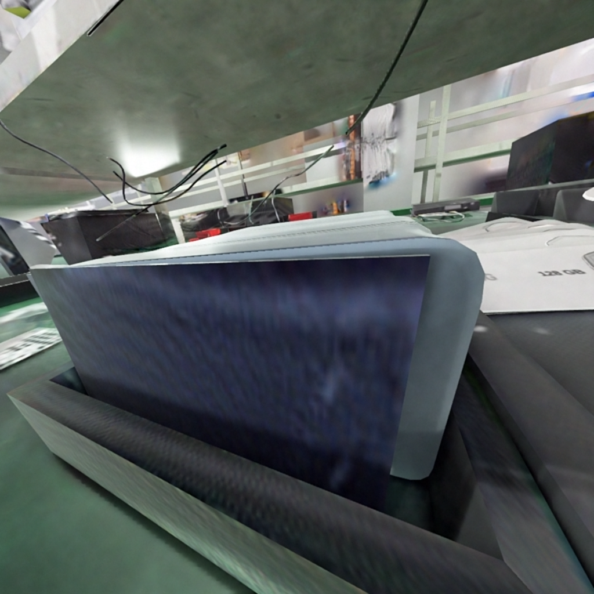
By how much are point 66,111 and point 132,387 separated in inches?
32.38

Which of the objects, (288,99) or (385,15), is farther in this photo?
(288,99)

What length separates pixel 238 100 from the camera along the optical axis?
55.2 cm

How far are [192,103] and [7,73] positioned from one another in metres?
0.345

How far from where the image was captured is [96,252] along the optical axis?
1.027 m

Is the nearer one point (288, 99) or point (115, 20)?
point (115, 20)

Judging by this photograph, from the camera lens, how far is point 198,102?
53.8 cm

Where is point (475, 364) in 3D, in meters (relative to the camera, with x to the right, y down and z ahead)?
(0.066, 0.025, 0.074)

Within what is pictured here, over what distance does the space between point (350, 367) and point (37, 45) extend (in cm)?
74.1

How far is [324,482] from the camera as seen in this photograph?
0.065m

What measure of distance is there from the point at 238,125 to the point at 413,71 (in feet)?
1.774

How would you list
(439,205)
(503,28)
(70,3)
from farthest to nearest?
1. (439,205)
2. (503,28)
3. (70,3)

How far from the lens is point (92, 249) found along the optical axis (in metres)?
1.011

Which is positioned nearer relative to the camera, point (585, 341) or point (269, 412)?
point (269, 412)

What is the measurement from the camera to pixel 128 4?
29.1cm

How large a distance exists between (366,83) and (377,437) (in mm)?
836

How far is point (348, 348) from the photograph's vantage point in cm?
4.9

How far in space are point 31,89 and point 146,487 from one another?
79.2 cm

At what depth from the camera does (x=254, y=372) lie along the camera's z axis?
6.3 cm

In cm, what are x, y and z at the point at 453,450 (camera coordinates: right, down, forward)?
(4.7, 4.6, 6.0)

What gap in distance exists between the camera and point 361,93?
609mm

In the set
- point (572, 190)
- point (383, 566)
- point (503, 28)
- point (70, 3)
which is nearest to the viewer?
point (383, 566)

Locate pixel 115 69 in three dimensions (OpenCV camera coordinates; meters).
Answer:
(-0.363, -0.455, 0.399)
